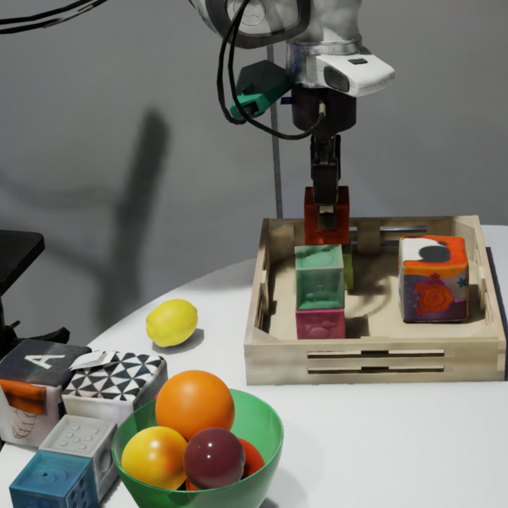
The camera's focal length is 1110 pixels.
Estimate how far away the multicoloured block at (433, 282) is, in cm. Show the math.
Real size ≈ 10.2 cm
Opposite edges: (433, 235), (433, 321)
Size in the image = 321 − 235 = 86 px
Depth = focal length × real size ÷ size in the image = 1110 × 10.2 ÷ 86 = 131.7 cm
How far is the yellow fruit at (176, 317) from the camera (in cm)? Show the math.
Real size ≈ 5.9 cm
Opposite edges: (152, 340), (191, 304)
Size in the image = √((191 − 152)² + (340 − 304)²) = 53 px
Depth = focal length × real size ÷ size in the image = 1110 × 5.9 ÷ 53 = 123.6 cm
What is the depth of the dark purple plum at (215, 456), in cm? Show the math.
Real size ≈ 5.2 cm
Opposite edges: (183, 462), (244, 452)
Size in the image = √((244 − 183)² + (462 − 452)²) = 62 px
Depth = focal length × real size ÷ size in the image = 1110 × 5.2 ÷ 62 = 93.1 cm
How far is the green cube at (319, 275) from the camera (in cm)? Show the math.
Real size ≈ 7.3 cm
Opposite edges: (318, 245), (321, 309)
Size in the image = √((321 − 318)² + (309 − 245)²) = 64 px
Depth = focal length × real size ÷ size in the image = 1110 × 7.3 ÷ 64 = 126.6 cm
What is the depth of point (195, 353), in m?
1.268
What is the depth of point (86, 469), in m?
1.007
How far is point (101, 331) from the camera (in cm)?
236.4
